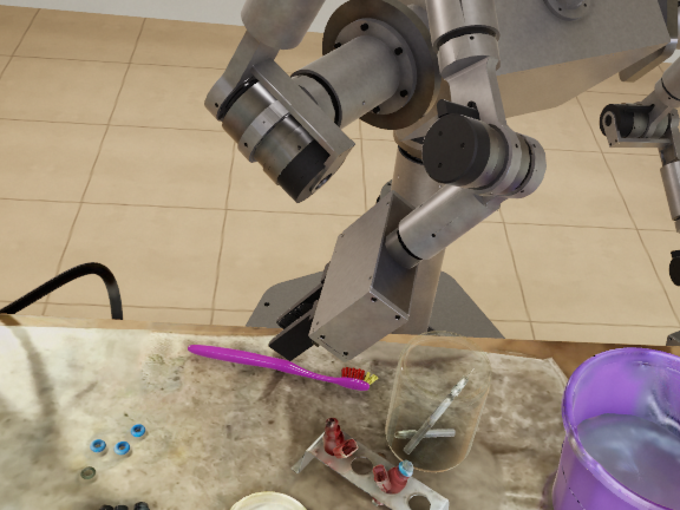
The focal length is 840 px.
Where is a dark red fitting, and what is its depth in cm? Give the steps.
Pixel: (334, 444)
Endpoints: (324, 427), (349, 456)
Apparent size = √((349 − 324)² + (456 − 427)²) = 38 px
Physical size ≈ 3.4 cm
Distance = focal length × physical size / apparent size = 840 × 3.4 / 38 = 75.2 cm
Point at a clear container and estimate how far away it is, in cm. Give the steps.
Pixel: (424, 384)
Endpoints: (422, 470), (453, 333)
Apparent size = √((453 − 422)² + (470 − 333)²) = 140 px
Physical size ≈ 13.2 cm
Distance = focal length × physical size / apparent size = 840 × 13.2 / 140 = 79.2 cm
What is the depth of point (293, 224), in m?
2.528
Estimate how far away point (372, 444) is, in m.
0.814
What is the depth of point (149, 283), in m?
2.282
